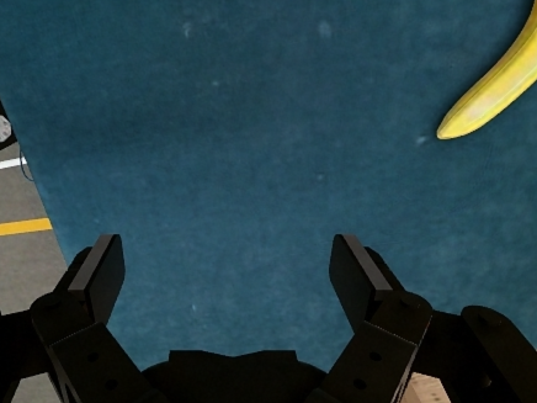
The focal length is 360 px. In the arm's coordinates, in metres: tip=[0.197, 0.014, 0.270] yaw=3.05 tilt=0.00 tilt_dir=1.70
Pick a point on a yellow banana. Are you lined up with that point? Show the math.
Yellow banana: pixel (478, 107)
Going straight down, the gripper lands at: (222, 116)
Offset right in the picture ≈ 0.256 m
Offset up in the picture ≈ 0.015 m
Picture right, in the arm's axes = (cos(yaw), sin(yaw)) = (cos(3.05), sin(3.05)) = (-0.996, 0.091)
Picture up, in the arm's axes = (-sin(yaw), cos(yaw)) = (-0.091, -0.996)
Move = offset right * picture right + offset up * picture up = 0.256 * (-0.996, 0.091) + 0.015 * (-0.091, -0.996) = (-0.256, 0.008) m
New position = tip + move = (0.197, 0.014) + (-0.256, 0.008) = (-0.059, 0.022) m
Length of the move = sqrt((-0.256)^2 + 0.008^2) = 0.256 m
Lined up (within 0.02 m)? 0.256 >= 0.02, so no
